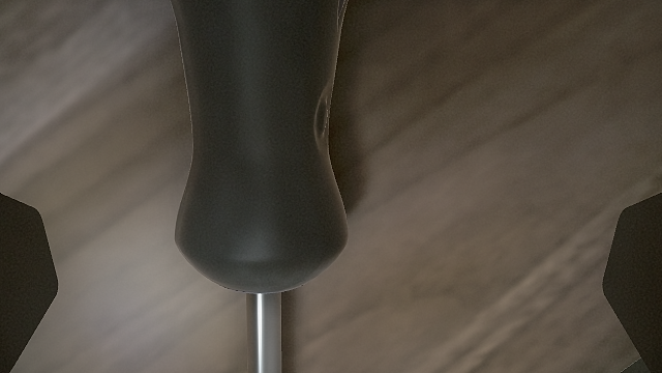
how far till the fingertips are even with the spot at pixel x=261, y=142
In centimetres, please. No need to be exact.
2
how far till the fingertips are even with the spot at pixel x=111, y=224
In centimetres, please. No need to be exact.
4
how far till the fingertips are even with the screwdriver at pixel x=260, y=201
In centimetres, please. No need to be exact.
2
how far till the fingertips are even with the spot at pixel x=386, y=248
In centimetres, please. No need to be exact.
4
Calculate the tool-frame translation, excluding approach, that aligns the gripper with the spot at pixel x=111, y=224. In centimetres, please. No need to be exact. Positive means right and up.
(-4, -2)
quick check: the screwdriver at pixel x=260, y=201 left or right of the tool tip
left
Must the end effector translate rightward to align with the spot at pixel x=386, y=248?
Yes.
